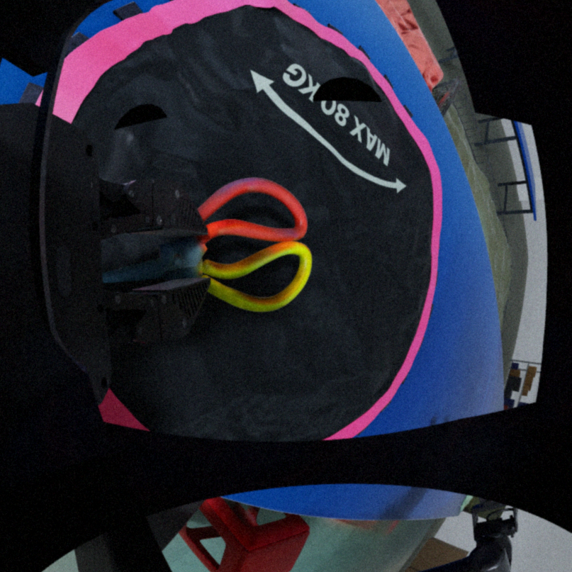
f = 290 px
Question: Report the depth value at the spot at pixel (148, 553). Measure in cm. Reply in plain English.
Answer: Relative to the camera, the spot at pixel (148, 553) sits at a depth of 40.0 cm.

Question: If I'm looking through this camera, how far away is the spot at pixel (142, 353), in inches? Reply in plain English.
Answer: The spot at pixel (142, 353) is at a depth of 9.9 in.

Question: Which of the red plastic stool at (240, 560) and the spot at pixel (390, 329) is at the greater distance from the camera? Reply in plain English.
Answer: Of the red plastic stool at (240, 560) and the spot at pixel (390, 329), the one sitting further away is the red plastic stool at (240, 560).

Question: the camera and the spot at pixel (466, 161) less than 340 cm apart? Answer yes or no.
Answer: yes

